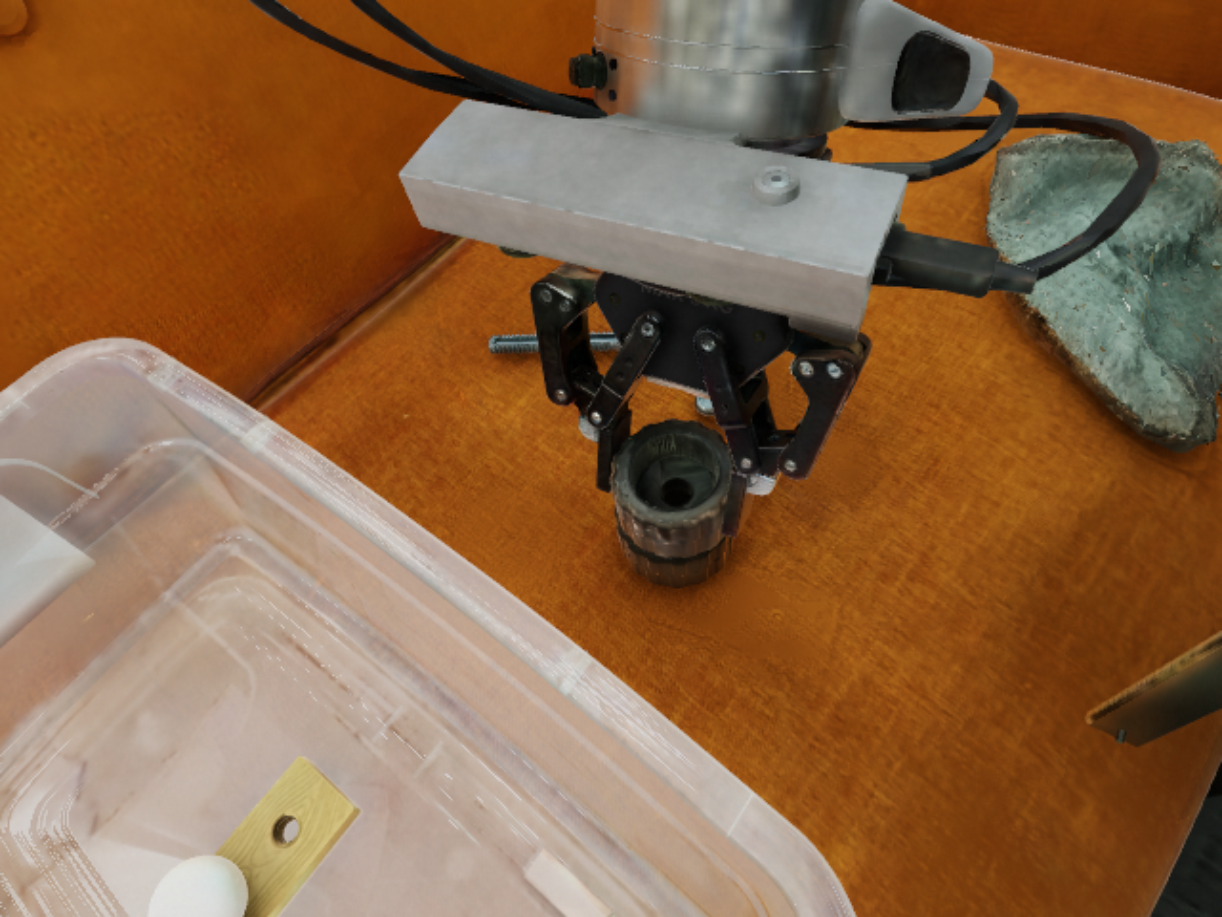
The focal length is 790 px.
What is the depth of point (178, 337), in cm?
43.9
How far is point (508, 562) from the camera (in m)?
0.422
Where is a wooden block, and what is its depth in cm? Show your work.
Position in the image: (283, 864)
Edge pixels: (248, 814), (314, 870)
Size in pixels = √((314 - 248)² + (870 - 814)²) = 87 px
Actual size ≈ 4.1 cm
Depth = focal length × actual size / size in pixels = 790 × 4.1 / 87 = 37.2 cm
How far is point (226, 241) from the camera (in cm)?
43.7
